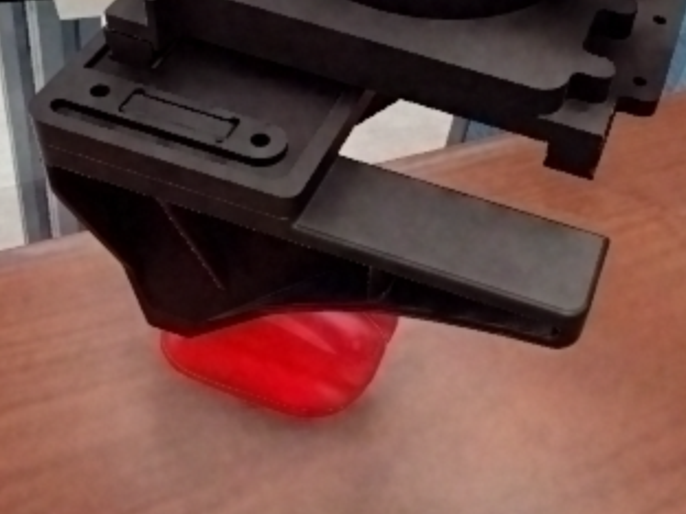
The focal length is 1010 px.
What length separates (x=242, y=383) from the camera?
28.0 centimetres

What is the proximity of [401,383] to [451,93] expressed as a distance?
161 mm

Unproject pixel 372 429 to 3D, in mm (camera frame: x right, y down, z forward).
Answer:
(9, 51, 302)

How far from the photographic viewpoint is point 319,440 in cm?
29.7

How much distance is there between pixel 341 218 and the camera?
0.171m

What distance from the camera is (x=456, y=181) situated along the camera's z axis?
0.374 meters

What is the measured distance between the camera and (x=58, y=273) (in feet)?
1.062

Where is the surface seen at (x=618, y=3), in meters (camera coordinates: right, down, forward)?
(0.049, -0.045, 0.176)

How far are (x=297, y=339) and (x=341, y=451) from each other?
4.4 centimetres

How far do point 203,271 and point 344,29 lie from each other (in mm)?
75

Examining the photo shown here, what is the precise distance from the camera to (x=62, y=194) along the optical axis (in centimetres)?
19.1

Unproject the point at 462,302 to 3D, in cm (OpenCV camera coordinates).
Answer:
(2.1, 0.8, 17.5)

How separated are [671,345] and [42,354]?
202 mm

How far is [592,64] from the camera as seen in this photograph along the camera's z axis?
164 millimetres

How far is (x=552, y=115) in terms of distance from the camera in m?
0.163

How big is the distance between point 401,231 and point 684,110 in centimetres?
29.4

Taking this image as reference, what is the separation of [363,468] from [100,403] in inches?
3.03

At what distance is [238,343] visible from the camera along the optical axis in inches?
10.74
